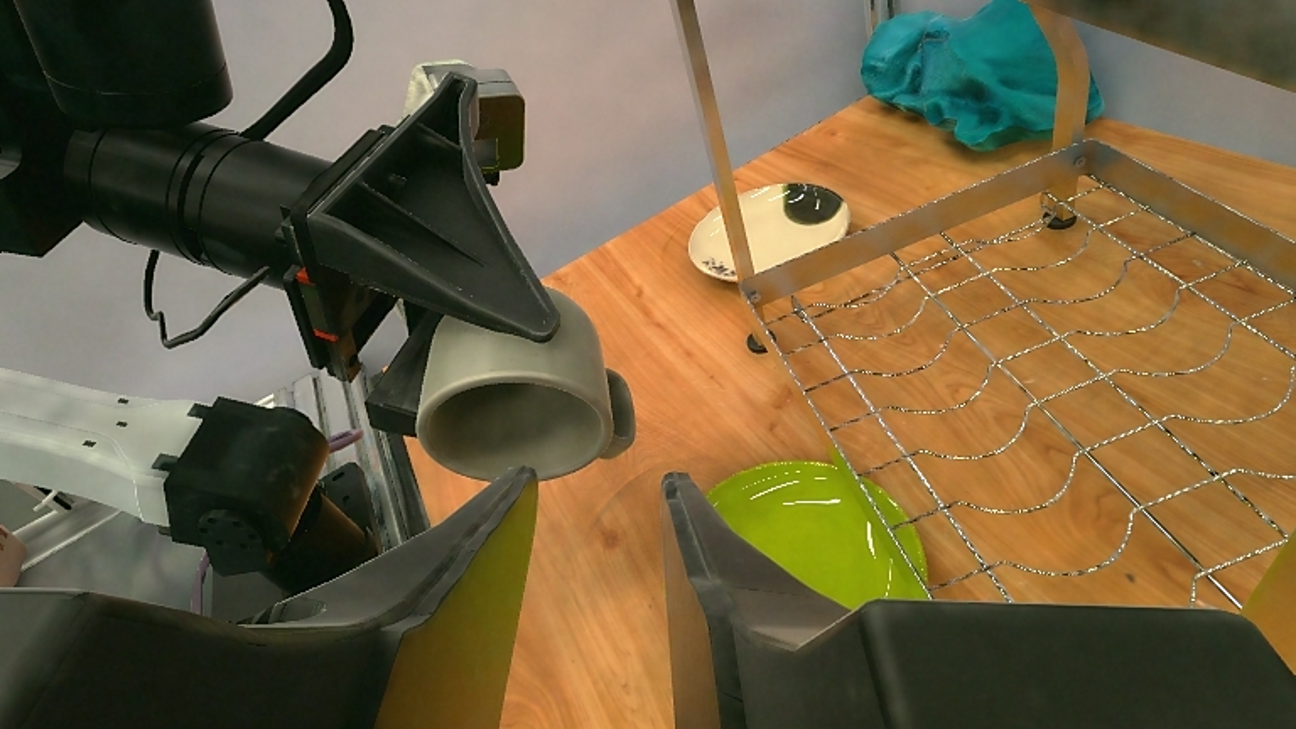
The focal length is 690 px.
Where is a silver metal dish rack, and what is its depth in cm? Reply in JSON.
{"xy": [1209, 29], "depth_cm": 8.4}
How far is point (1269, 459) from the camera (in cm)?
38.1
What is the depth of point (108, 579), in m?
0.61
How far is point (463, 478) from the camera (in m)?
0.56
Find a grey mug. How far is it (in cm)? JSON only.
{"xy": [508, 422], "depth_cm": 27.2}
